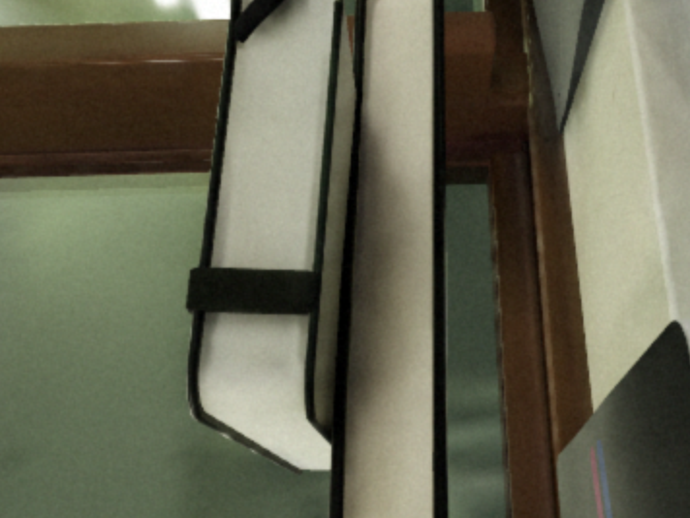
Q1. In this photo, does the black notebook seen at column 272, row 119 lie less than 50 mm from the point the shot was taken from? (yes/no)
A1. No

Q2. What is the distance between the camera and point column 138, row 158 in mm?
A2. Roughly 542 mm from the viewpoint.

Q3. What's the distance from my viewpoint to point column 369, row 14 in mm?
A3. That's 151 mm.

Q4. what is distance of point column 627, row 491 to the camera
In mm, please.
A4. Somewhere near 212 mm.

